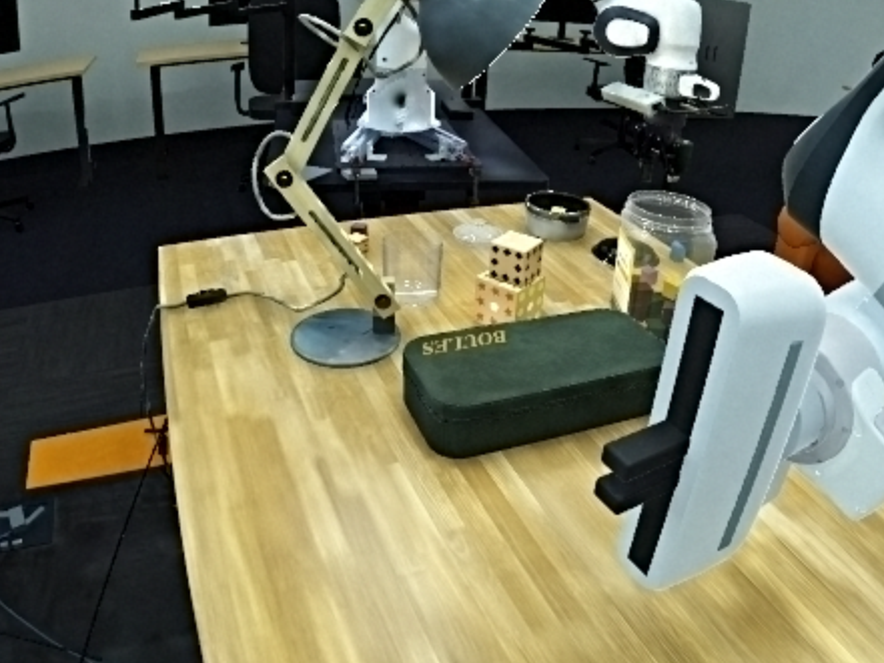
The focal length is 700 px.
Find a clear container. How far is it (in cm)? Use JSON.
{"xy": [417, 259], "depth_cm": 96.4}
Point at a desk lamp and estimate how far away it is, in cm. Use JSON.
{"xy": [486, 11], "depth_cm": 65.3}
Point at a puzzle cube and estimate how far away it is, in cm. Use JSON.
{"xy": [514, 247], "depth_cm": 91.7}
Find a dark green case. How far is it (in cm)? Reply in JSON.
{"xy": [454, 383], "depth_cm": 72.4}
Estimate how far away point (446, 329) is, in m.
0.967
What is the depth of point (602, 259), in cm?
119.5
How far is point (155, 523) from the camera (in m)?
1.529
